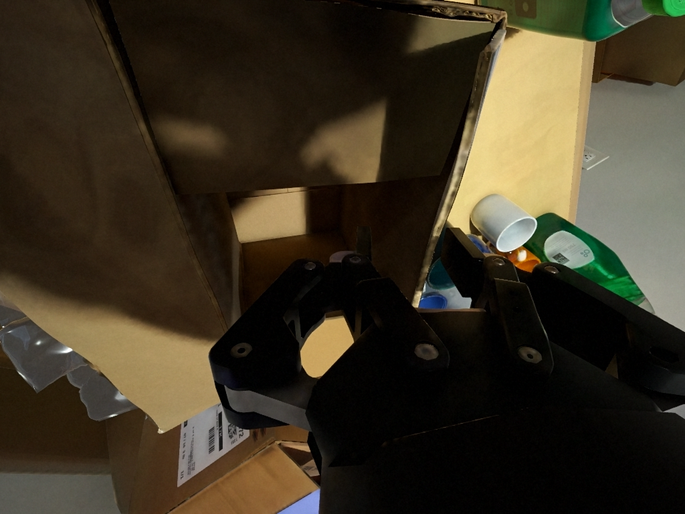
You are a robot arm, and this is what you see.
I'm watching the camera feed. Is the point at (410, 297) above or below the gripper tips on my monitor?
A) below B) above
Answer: A) below
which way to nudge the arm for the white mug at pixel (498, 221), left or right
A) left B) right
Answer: B) right
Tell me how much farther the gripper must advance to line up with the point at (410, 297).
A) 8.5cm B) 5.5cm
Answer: A) 8.5cm
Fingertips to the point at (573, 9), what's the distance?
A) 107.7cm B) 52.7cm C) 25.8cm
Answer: C) 25.8cm
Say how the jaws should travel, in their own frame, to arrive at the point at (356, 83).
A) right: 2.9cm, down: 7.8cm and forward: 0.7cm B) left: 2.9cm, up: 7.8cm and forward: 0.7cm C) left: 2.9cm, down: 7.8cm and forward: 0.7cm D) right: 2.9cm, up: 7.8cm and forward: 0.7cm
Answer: B) left: 2.9cm, up: 7.8cm and forward: 0.7cm
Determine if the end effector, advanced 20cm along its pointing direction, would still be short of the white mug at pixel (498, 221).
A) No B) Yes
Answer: B) Yes
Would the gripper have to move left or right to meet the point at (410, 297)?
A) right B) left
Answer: A) right
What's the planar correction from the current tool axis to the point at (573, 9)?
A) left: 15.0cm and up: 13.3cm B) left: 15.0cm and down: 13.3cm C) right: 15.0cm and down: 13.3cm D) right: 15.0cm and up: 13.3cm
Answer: D) right: 15.0cm and up: 13.3cm
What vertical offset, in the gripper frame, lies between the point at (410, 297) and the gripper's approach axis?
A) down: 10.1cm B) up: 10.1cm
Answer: A) down: 10.1cm
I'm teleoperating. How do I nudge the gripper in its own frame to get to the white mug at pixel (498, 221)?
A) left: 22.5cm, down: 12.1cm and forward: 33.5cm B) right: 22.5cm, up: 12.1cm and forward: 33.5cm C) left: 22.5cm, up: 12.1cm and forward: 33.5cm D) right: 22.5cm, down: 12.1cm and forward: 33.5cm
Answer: D) right: 22.5cm, down: 12.1cm and forward: 33.5cm
